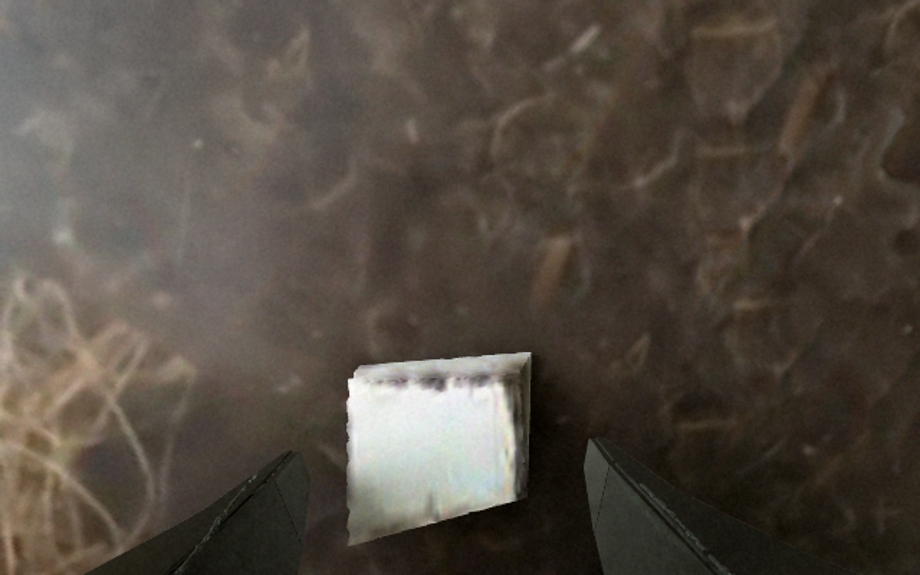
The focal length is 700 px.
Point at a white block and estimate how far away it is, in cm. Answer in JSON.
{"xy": [423, 443], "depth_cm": 14.1}
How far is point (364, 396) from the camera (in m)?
0.146
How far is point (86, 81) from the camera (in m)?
0.140
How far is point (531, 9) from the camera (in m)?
0.144
